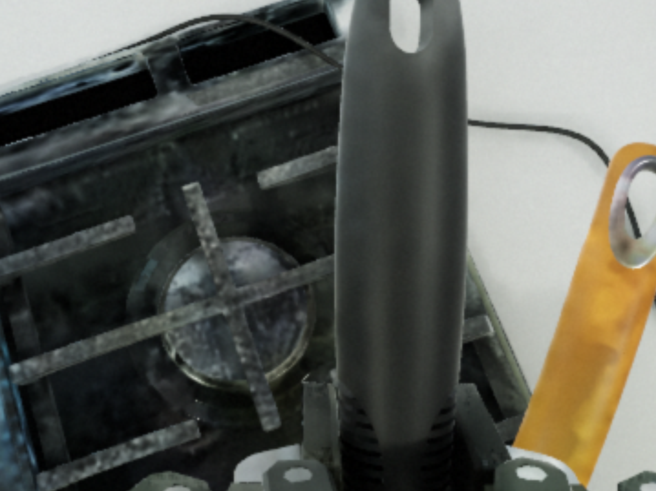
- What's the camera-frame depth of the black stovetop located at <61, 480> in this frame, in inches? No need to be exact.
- The black stovetop located at <61, 480> has a depth from the camera of 17 in.
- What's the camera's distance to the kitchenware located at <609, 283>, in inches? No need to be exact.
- The camera depth at the kitchenware located at <609, 283> is 11 in.
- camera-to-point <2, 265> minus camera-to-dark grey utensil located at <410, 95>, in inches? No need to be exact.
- Behind the dark grey utensil located at <410, 95>, at a greater camera distance, sits point <2, 265>, by 13 in.
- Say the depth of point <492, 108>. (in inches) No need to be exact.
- In this image, the depth of point <492, 108> is roughly 21 in.
